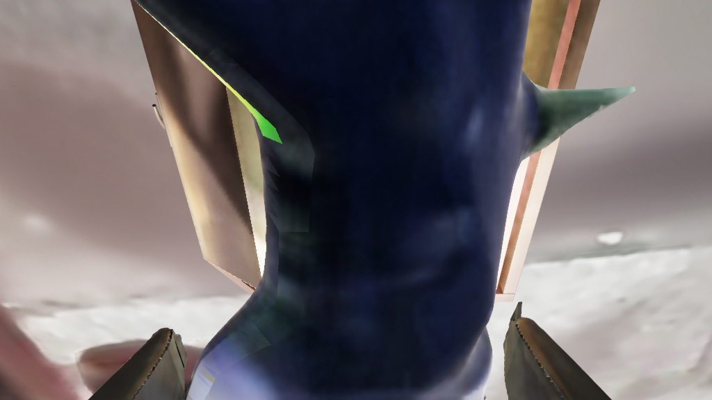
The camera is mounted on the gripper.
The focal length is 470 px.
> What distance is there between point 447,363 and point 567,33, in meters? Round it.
0.07
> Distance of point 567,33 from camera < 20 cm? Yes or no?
yes
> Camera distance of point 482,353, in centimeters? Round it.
9
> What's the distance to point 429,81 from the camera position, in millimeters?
39
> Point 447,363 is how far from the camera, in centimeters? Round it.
7
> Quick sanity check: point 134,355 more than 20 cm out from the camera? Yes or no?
no
